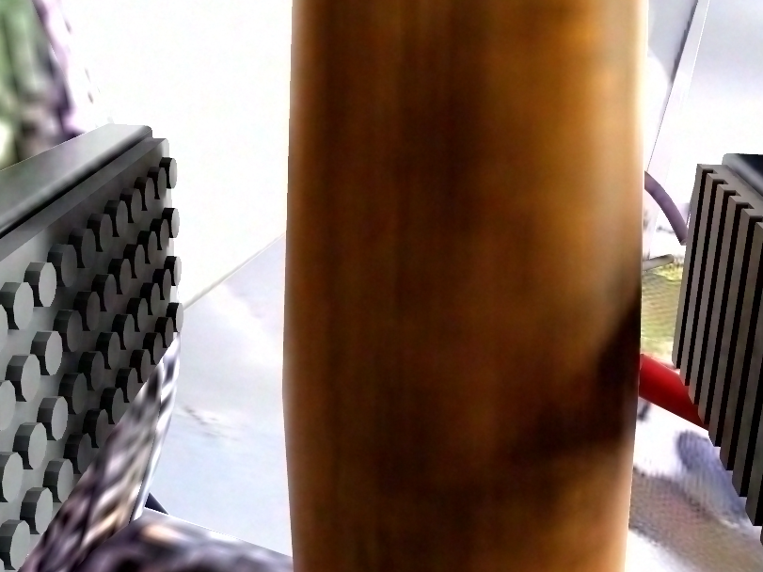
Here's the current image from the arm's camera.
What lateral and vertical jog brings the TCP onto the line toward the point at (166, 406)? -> Left by 4.2 centimetres; down by 3.7 centimetres.
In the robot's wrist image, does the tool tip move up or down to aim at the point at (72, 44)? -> Up.
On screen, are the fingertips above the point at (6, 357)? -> Yes.
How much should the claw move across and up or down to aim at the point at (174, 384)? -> Left by 4.1 centimetres; down by 3.5 centimetres.
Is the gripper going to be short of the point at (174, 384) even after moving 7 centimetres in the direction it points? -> No.
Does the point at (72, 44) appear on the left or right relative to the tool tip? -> Left.
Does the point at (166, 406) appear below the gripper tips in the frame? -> Yes.
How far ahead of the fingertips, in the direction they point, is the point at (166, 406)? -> 3.5 centimetres.
